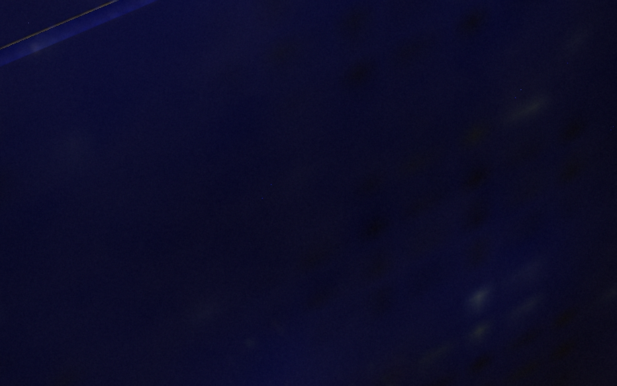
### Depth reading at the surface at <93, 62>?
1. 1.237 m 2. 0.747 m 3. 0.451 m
3. 0.451 m

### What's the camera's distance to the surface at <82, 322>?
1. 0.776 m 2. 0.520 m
2. 0.520 m

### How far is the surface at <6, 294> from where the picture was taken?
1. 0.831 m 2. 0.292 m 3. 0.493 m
3. 0.493 m

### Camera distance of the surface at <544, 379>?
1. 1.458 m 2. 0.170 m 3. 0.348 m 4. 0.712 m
4. 0.712 m

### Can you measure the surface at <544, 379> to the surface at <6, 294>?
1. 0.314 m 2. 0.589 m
1. 0.314 m

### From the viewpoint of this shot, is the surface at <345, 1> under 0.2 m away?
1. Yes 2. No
2. No

